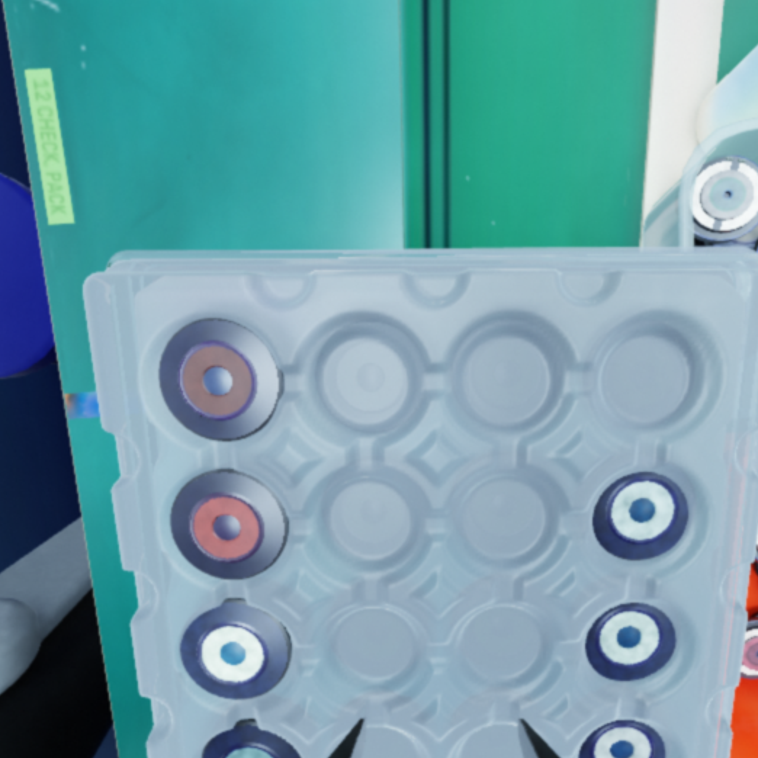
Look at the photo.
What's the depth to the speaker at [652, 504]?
6.5 inches
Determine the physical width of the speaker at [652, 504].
1.7 inches
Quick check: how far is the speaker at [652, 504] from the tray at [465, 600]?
3.7 inches
